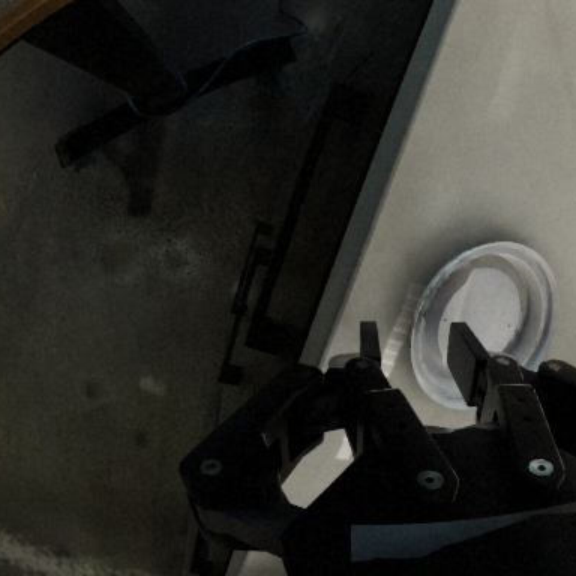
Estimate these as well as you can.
Determine if the end effector, advanced 4 cm along its pointing direction, would still be short of the spot at (350, 267).
a) Yes b) No
Answer: b)
By how much, and which way, is the spot at (350, 267) off to the side of the gripper?
a) 2.8 cm right b) 2.8 cm left
Answer: b)
What distance along the pointing axis separates the jaws from the spot at (498, 251)?
a) 3.9 cm b) 2.1 cm
Answer: b)
How far ahead, along the approach direction, is the spot at (321, 266) from the gripper fingers?
a) 15.7 cm b) 3.9 cm c) 31.3 cm d) 7.8 cm
Answer: d)
For the fingers to point straight at the spot at (498, 251), how much horizontal and vertical travel is needed?
a) 4.6 cm left and 3.8 cm up b) 4.6 cm right and 3.8 cm up c) 4.6 cm left and 3.8 cm down d) 4.6 cm right and 3.8 cm down
Answer: b)
Quick one: in the hand's frame, is the spot at (321, 266) up or down from the tool line, and how far?
Answer: 1.5 cm up
In the gripper's own coordinates, how far up or down is the spot at (350, 267) from its approach axis?
a) 2.8 cm up b) 2.8 cm down
Answer: a)
